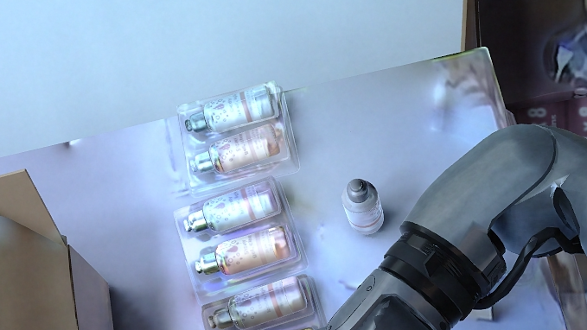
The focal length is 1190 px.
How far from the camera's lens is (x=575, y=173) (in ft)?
2.314

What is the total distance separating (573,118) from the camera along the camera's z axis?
4.900 ft

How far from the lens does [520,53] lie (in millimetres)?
1529

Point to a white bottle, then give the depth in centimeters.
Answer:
(227, 108), 101.2 centimeters

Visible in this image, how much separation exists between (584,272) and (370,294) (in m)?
0.854

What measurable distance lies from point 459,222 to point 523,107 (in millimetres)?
834

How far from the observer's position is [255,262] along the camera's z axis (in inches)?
37.80

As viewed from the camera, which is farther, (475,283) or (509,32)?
(509,32)

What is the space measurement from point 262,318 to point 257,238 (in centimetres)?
6.5

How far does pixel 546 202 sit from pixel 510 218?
0.024 meters

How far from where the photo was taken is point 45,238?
2.943ft

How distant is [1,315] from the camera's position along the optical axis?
841 mm

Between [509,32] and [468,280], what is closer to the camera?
[468,280]

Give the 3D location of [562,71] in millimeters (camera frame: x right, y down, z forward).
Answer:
(335, -117, 1506)

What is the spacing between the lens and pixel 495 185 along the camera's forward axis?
0.722 metres

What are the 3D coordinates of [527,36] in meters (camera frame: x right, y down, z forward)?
(0.298, -0.163, 1.535)

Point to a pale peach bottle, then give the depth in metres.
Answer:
[243, 251], 0.958 metres

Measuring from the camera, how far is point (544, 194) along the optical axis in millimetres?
713

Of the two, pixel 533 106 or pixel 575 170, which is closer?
pixel 575 170
